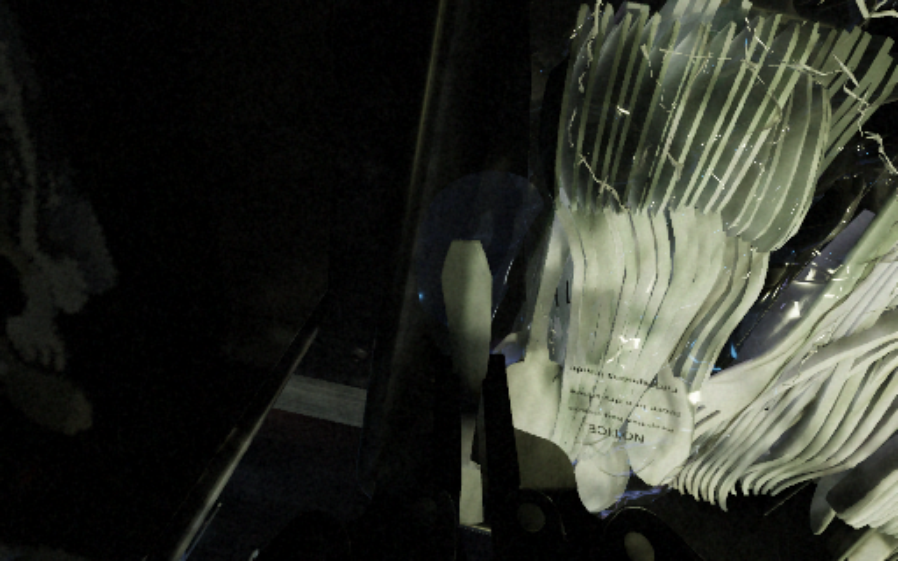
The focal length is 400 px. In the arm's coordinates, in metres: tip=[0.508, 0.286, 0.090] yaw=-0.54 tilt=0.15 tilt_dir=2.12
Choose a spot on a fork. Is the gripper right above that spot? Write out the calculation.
Fork: pixel (835, 381)
Where the gripper would land: (472, 338)
Offset right in the picture ~ 0.136 m
Offset up in the picture ~ -0.027 m
Picture right, in the arm's axes = (cos(yaw), sin(yaw)) = (cos(-0.54), sin(-0.54)) = (0.858, -0.514)
Picture up, in the arm's axes = (-sin(yaw), cos(yaw)) = (0.514, 0.858)
Move = offset right * picture right + offset up * picture up = 0.136 * (0.858, -0.514) + (-0.027) * (0.514, 0.858) = (0.103, -0.093) m
Target = tip + move = (0.508, 0.286) + (0.103, -0.093) = (0.611, 0.193) m
Length of the move = sqrt(0.103**2 + (-0.093)**2) = 0.139 m
Lined up (within 0.02 m)? 0.139 >= 0.02, so no
